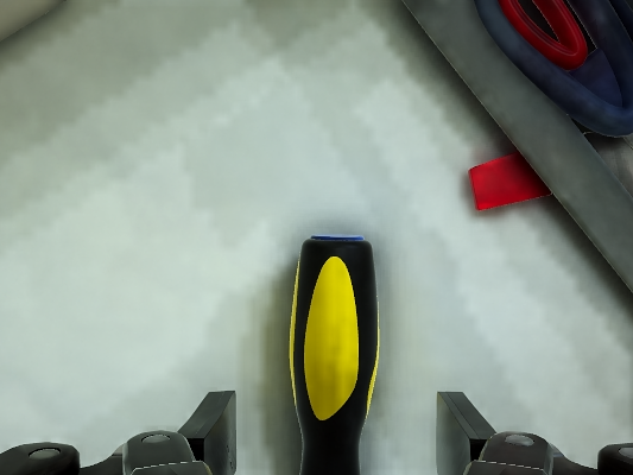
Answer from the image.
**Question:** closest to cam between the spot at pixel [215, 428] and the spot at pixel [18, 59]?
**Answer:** The spot at pixel [215, 428].

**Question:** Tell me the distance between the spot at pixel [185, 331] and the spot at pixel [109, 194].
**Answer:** Approx. 55 millimeters.

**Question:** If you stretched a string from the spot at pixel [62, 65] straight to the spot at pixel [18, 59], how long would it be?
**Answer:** Approx. 16 millimeters.

